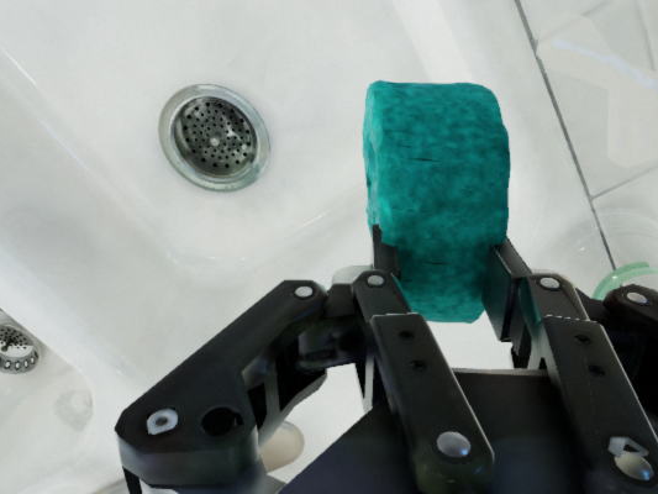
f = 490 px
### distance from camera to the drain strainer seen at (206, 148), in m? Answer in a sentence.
In camera coordinates, the drain strainer seen at (206, 148) has a depth of 0.531 m.

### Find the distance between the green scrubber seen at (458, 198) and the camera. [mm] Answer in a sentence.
Seen from the camera, the green scrubber seen at (458, 198) lies at a depth of 147 mm.

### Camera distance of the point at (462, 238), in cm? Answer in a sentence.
The point at (462, 238) sits 14.8 cm from the camera.

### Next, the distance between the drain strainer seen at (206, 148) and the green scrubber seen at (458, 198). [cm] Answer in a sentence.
Taking depth into account, the drain strainer seen at (206, 148) and the green scrubber seen at (458, 198) are 43.0 cm apart.

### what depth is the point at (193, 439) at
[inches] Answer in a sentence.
The point at (193, 439) lies at roughly 3.1 in from the camera.

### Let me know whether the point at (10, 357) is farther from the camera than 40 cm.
yes

